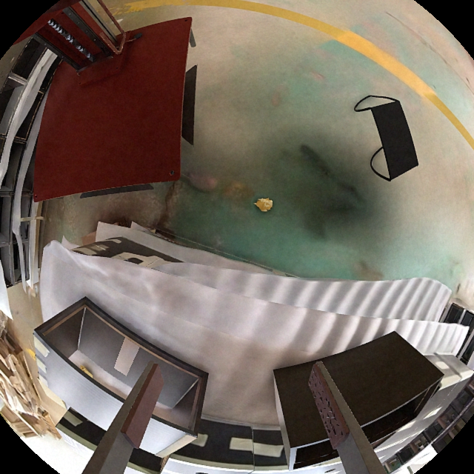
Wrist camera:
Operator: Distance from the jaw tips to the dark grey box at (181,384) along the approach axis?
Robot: Roughly 4.8 inches.
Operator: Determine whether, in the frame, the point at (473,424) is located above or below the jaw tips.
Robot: Below.
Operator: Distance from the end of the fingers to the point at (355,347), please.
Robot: Roughly 9.7 inches.
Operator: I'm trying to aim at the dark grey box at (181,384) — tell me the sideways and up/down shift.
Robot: Left by 3.3 inches, down by 6.1 inches.
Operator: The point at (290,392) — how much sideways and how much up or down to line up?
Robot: Right by 2.7 inches, down by 4.7 inches.
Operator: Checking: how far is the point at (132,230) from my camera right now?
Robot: Roughly 18.0 inches.
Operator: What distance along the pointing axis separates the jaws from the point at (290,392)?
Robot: Roughly 3.1 inches.
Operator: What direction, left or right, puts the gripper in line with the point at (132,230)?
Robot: Left.
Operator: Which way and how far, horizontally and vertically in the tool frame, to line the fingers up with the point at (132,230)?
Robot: Left by 10.1 inches, up by 2.2 inches.
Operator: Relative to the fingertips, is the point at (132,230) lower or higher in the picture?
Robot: Higher.
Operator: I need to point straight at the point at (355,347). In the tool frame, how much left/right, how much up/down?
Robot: Right by 7.2 inches, down by 4.0 inches.
